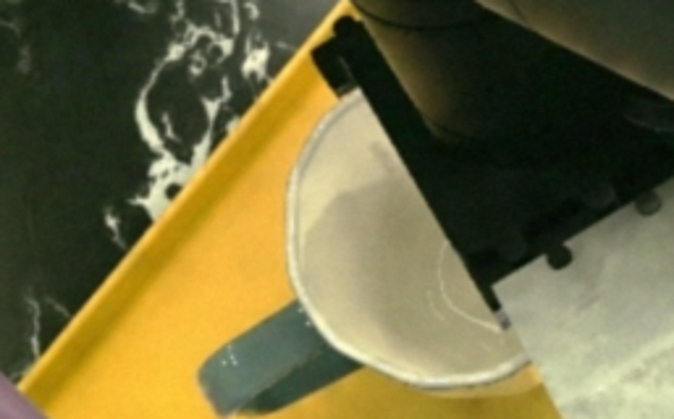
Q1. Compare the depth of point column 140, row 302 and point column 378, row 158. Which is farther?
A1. Of point column 140, row 302 and point column 378, row 158, the camera is farther from point column 140, row 302.

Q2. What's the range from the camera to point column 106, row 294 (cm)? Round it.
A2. The estimated depth of point column 106, row 294 from the camera is 64 cm.

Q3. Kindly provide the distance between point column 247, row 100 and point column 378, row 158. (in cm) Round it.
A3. Going straight from point column 247, row 100 to point column 378, row 158 covers 12 cm.

